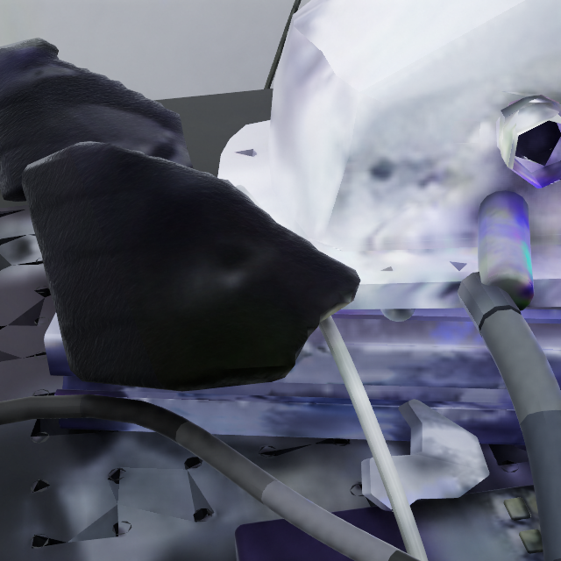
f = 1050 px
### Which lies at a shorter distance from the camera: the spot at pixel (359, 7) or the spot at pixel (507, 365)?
The spot at pixel (507, 365).

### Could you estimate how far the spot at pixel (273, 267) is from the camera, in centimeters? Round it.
About 29 centimeters.

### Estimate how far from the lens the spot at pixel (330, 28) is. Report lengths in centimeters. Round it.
About 35 centimeters.

